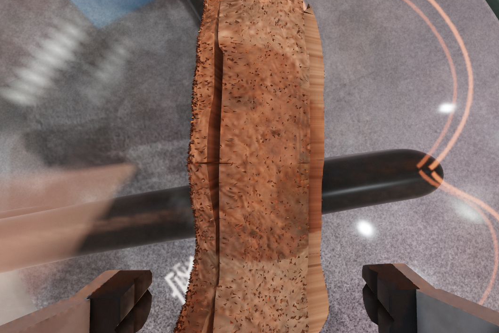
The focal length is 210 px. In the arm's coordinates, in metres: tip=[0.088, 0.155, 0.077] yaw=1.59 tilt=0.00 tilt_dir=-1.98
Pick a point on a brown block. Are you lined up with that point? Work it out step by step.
Brown block: pixel (277, 81)
Going straight down, the gripper lands at: (259, 273)
Error right in the picture ≈ 0.008 m
Error up in the picture ≈ 0.080 m
Picture right, in the arm's axes = (cos(yaw), sin(yaw)) = (cos(1.59), sin(1.59)) = (-0.019, 1.000)
Picture up, in the arm's axes = (-sin(yaw), cos(yaw)) = (-1.000, -0.019)
Move = error right * picture right + error up * picture up = 0.008 * (-0.019, 1.000) + 0.080 * (-1.000, -0.019) = (-0.080, 0.006) m
Goal = tip + move = (0.088, 0.155) + (-0.080, 0.006) = (0.008, 0.161) m
Distance to move = sqrt((-0.080)^2 + 0.006^2) = 0.080 m
Lined up (within 0.02 m)? 0.080 >= 0.02, so no
